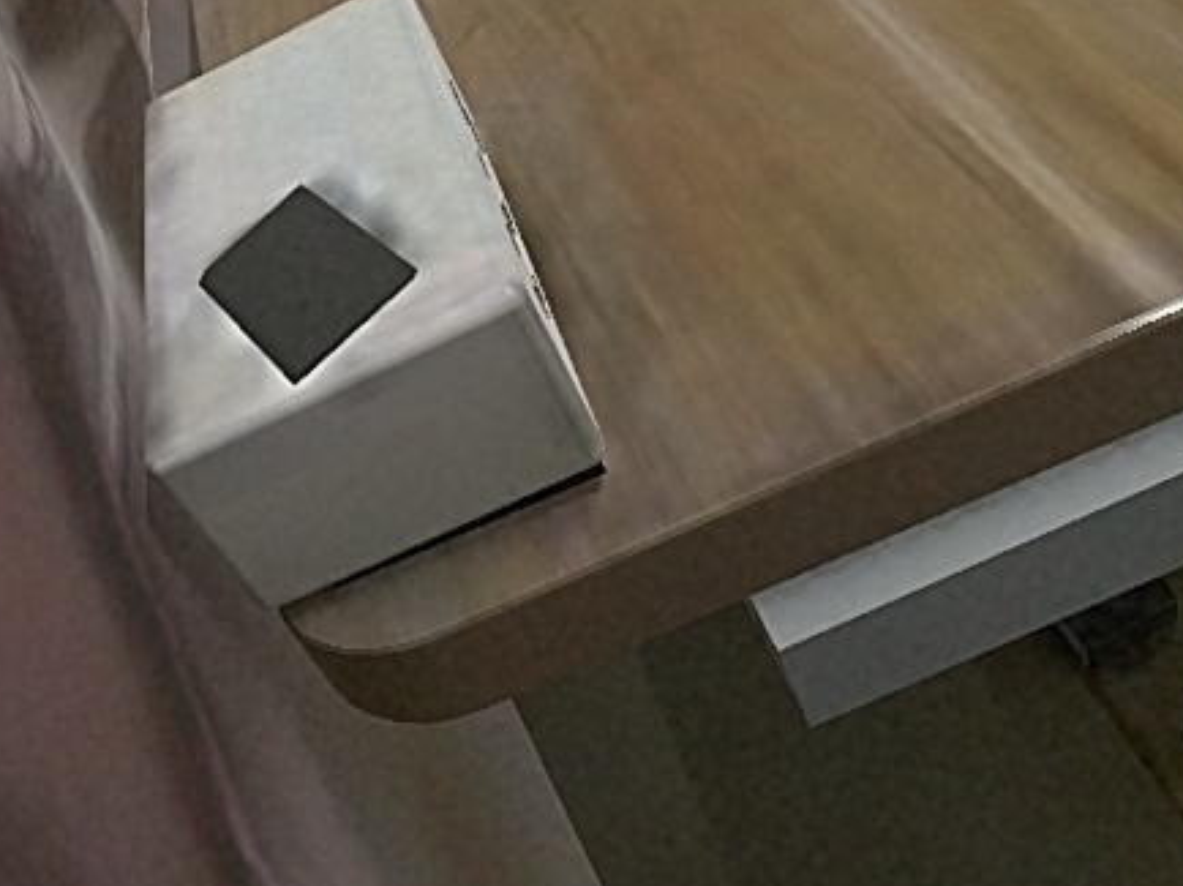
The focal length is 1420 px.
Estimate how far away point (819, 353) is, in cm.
26.2
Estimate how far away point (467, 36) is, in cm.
40.8
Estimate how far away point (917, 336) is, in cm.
25.5
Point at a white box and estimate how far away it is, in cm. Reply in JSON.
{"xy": [347, 192], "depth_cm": 27.7}
